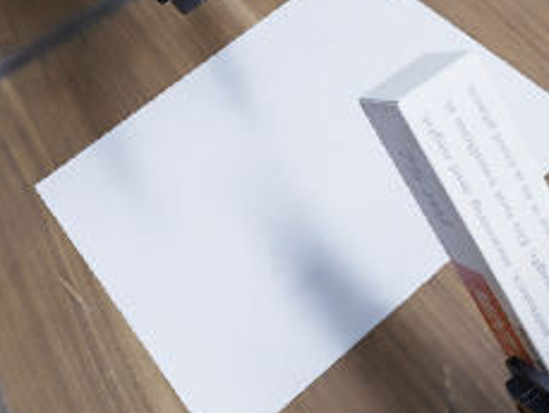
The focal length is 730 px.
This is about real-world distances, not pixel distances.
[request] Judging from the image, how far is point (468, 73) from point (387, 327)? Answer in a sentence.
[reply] distance from point (468, 73) to point (387, 327) is roughly 21.8 cm
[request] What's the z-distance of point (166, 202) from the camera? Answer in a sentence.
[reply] Point (166, 202) sits 45.8 cm from the camera.
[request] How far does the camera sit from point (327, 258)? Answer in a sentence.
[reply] Point (327, 258) appears at a camera distance of 42.1 cm.
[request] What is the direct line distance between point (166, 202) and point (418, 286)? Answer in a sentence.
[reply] The distance separating point (166, 202) and point (418, 286) is roughly 16.2 cm.
